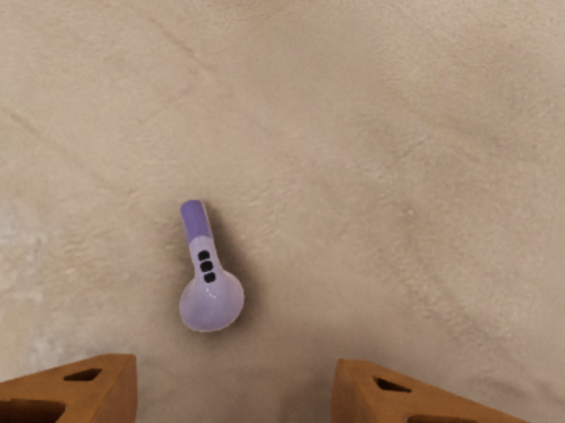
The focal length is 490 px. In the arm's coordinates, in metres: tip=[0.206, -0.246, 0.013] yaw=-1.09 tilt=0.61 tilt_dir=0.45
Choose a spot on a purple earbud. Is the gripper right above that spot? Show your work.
Purple earbud: at (211, 283)
Spot straight below the gripper: (233, 354)
Error right in the image ≈ -0.007 m
Error up in the image ≈ 0.017 m
Image right, in the arm's axes = (cos(yaw), sin(yaw)) = (cos(-1.09), sin(-1.09)) = (0.462, -0.887)
Image up, in the arm's axes = (-sin(yaw), cos(yaw)) = (0.887, 0.462)
Move = error right · image right + error up · image up = -0.007 · (0.462, -0.887) + 0.017 · (0.887, 0.462) = (0.012, 0.014) m
Target = tip + move = (0.206, -0.246) + (0.012, 0.014) = (0.218, -0.232) m
Distance to move = √(0.012² + 0.014²) = 0.018 m
Lined up (within 0.02 m)? 0.018 < 0.02, so yes
